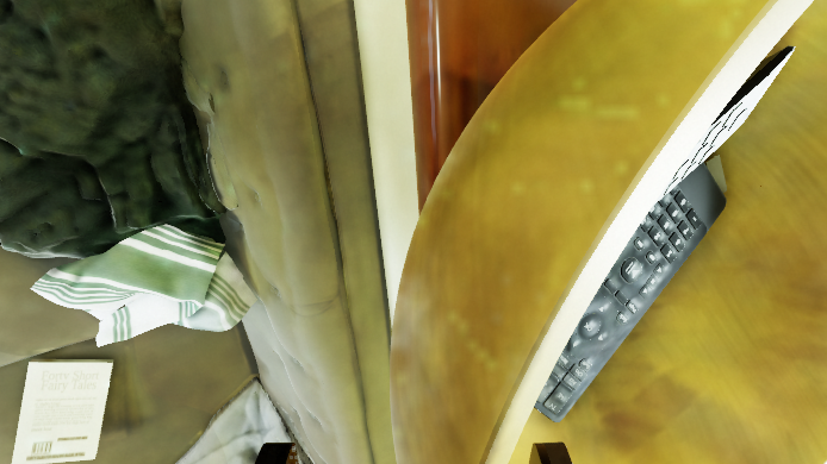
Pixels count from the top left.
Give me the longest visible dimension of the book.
Around 20.2 cm, longest side.

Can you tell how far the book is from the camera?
75.8 cm from the camera.

